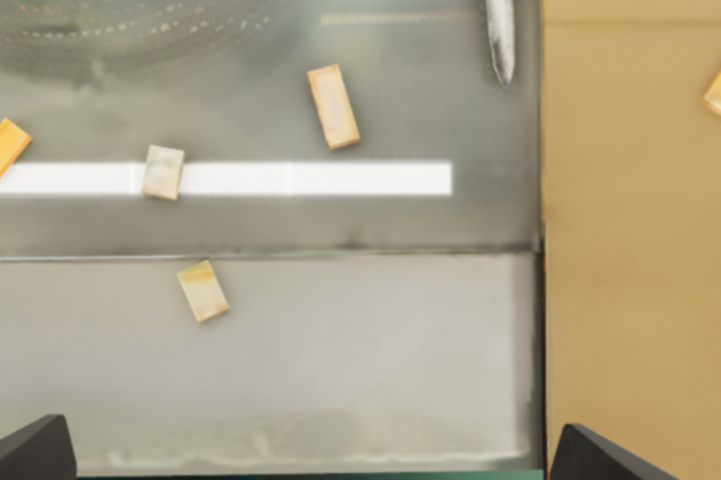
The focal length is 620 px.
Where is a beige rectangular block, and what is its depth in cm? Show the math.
Location: (207, 287)
Endpoints: (192, 266), (213, 315)
Apparent size = √((213 - 192)² + (315 - 266)²) = 53 px
Real size ≈ 1.9 cm
Depth = focal length · real size / apparent size = 620 · 1.9 / 53 = 22.2 cm
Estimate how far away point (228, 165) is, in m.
0.226
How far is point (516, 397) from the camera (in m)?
0.224
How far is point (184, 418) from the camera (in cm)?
22.4
